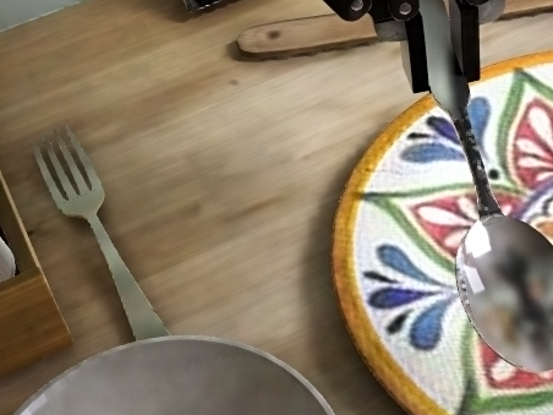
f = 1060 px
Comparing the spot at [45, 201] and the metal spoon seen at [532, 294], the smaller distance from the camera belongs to the metal spoon seen at [532, 294].
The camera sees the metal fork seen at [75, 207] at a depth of 558 millimeters.
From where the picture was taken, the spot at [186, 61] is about 632 millimeters away.
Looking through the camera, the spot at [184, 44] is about 644 millimeters away.
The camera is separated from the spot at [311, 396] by 402 millimeters.
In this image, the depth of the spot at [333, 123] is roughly 579 millimeters.
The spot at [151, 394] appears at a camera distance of 434 millimeters.
